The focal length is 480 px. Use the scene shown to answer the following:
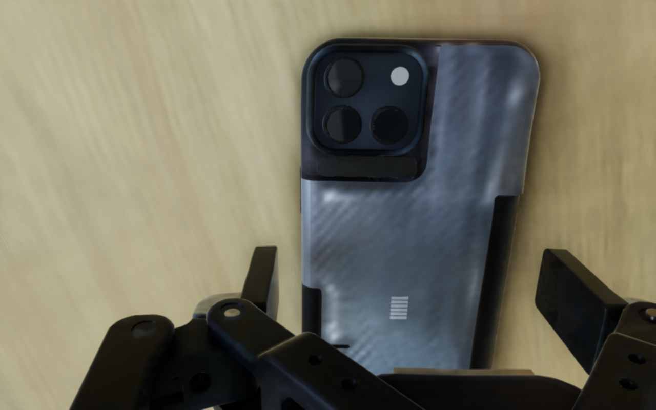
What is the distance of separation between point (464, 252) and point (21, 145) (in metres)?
0.155

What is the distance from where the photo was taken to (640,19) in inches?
6.07

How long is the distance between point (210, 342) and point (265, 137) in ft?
0.255

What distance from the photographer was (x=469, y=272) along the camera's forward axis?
0.168 m

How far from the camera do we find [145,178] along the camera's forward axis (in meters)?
0.169

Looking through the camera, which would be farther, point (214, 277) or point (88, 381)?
point (214, 277)

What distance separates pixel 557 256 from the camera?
5.89 inches

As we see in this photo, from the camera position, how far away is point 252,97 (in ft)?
0.525

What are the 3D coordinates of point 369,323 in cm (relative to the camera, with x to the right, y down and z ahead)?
(1.5, 4.3, 17.5)

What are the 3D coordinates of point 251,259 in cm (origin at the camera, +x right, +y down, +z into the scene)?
(-2.3, 1.6, 14.5)

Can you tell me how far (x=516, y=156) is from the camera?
0.508 ft

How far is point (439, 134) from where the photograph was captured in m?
0.152

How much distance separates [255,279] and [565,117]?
4.59 inches

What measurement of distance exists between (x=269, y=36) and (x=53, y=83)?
7.2cm

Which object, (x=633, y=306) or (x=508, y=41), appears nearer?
(x=633, y=306)

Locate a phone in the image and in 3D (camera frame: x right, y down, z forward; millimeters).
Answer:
(395, 144), at (21, -19, 153)

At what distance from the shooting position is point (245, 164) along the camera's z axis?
168 millimetres

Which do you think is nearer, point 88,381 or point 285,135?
point 88,381
